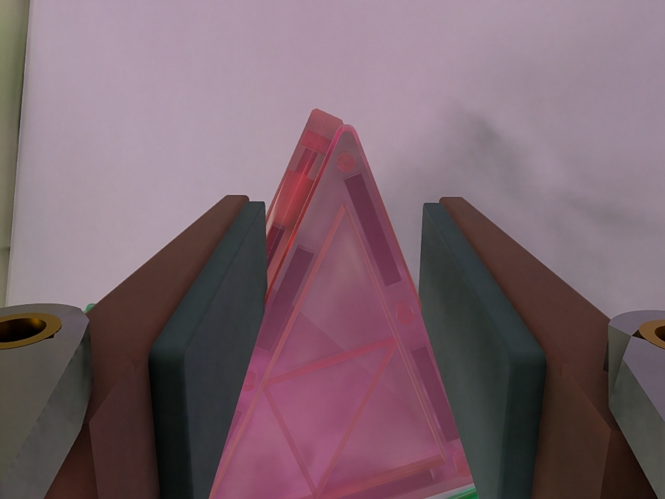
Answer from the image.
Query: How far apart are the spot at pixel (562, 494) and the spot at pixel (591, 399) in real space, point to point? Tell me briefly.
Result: 1.0 cm or so.
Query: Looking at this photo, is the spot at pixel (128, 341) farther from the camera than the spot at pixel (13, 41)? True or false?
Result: False.
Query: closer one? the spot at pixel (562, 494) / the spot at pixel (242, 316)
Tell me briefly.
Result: The spot at pixel (562, 494) is nearer.
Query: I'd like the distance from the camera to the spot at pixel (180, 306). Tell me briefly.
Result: Its depth is about 6.2 cm.
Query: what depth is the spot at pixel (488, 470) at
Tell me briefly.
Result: 5.9 cm from the camera.
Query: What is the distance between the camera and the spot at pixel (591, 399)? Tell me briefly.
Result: Around 4.3 cm.
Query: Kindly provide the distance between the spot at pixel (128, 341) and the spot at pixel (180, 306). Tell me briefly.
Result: It's about 1.0 cm.
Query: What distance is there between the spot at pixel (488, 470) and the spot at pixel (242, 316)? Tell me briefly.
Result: approx 3.9 cm
